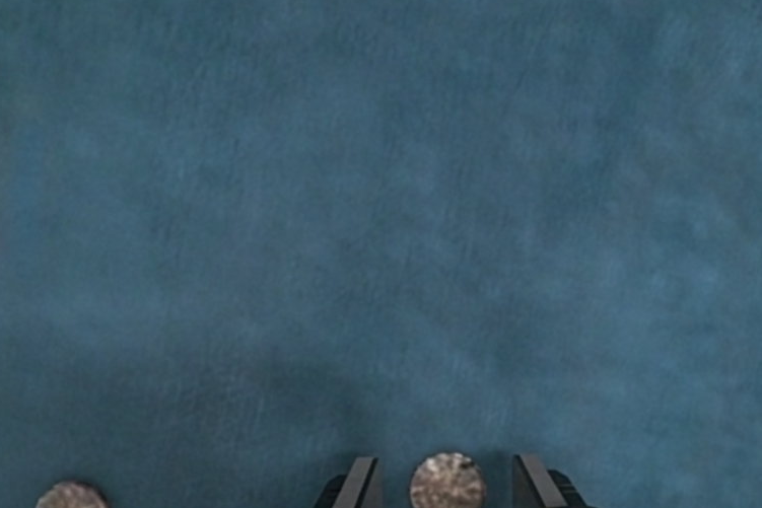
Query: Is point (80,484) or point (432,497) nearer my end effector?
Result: point (432,497)
